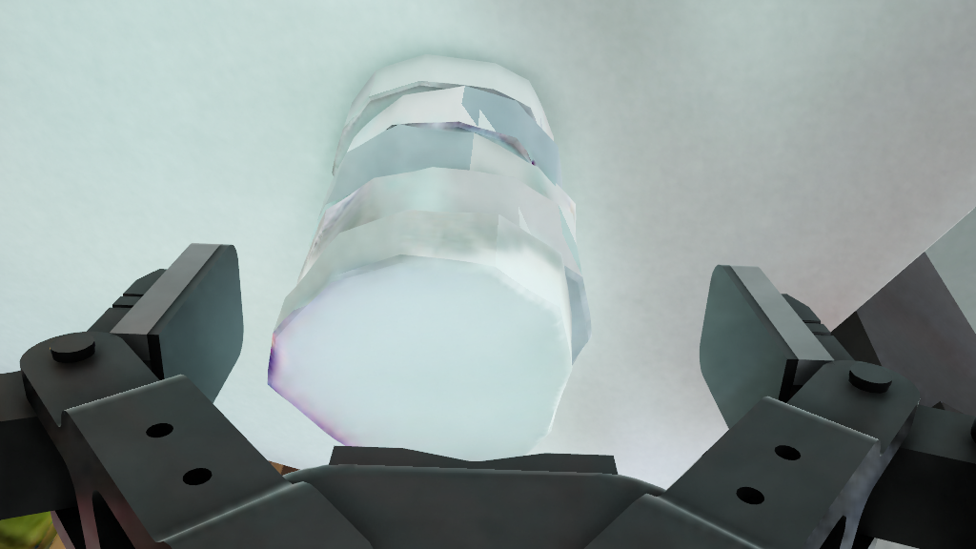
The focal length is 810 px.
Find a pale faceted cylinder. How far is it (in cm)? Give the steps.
Pixel: (516, 129)
Edge pixels: (379, 113), (556, 144)
Span in the image = √((556 − 379)² + (144 − 113)²) = 180 px
Physical span ≈ 6.0 cm
Depth = focal length × physical span ÷ span in the image = 810 × 6.0 ÷ 180 = 27.0 cm
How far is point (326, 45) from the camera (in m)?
0.282
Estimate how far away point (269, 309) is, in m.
0.362
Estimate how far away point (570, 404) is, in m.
0.392
